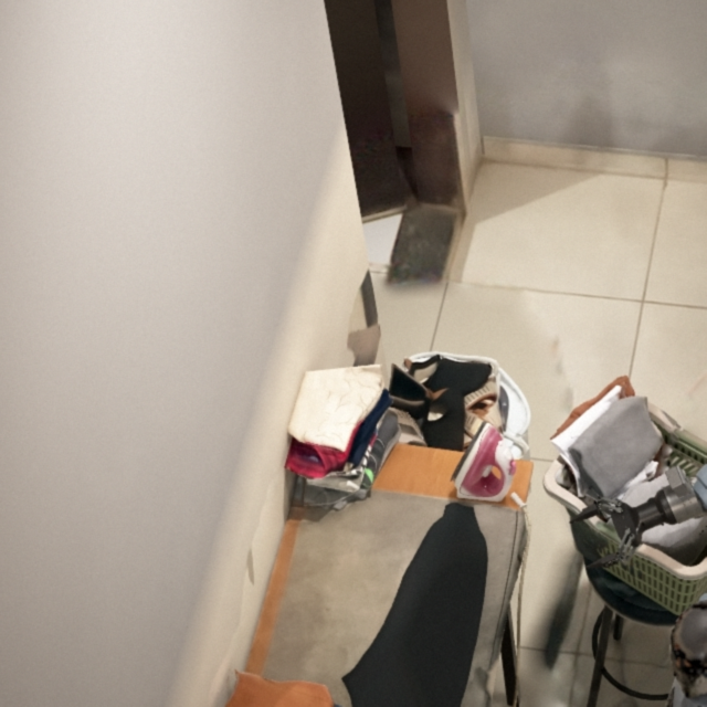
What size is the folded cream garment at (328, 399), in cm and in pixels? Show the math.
Real size ≈ 14.9 cm
Edge pixels: (298, 390), (370, 412)
Apparent size = √((370 − 298)² + (412 − 390)²) = 75 px
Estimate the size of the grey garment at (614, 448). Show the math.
Real size ≈ 19.9 cm
Edge pixels: (581, 482), (648, 415)
Apparent size = √((648 − 581)² + (482 − 415)²) = 95 px
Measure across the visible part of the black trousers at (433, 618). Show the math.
Real size ≈ 18.5 cm
Edge pixels: (395, 596), (475, 643)
Apparent size = √((475 − 395)² + (643 − 596)²) = 93 px
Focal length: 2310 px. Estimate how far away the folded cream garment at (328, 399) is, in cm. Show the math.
Distance = focal length × real size ÷ apparent size = 2310 × 14.9 ÷ 75 = 458.9 cm
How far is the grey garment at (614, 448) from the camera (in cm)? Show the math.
Distance = focal length × real size ÷ apparent size = 2310 × 19.9 ÷ 95 = 483.9 cm
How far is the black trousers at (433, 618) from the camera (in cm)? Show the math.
Distance = focal length × real size ÷ apparent size = 2310 × 18.5 ÷ 93 = 459.5 cm
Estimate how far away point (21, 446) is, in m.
3.101
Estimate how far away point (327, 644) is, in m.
4.412
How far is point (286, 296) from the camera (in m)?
4.395
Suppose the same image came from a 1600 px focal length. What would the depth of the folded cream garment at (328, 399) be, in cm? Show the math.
Distance = focal length × real size ÷ apparent size = 1600 × 14.9 ÷ 75 = 317.9 cm
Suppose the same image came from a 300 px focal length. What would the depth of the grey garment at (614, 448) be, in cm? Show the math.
Distance = focal length × real size ÷ apparent size = 300 × 19.9 ÷ 95 = 62.8 cm
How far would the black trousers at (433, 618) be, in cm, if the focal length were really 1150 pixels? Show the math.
Distance = focal length × real size ÷ apparent size = 1150 × 18.5 ÷ 93 = 228.8 cm
